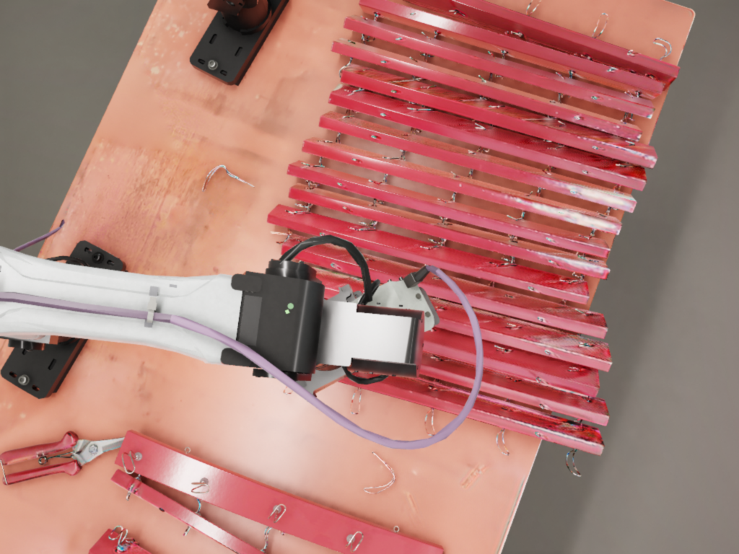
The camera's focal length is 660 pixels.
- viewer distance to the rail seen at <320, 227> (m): 0.82
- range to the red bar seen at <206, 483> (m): 0.78
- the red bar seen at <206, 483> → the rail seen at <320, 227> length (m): 0.34
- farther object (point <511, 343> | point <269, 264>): point <511, 343>
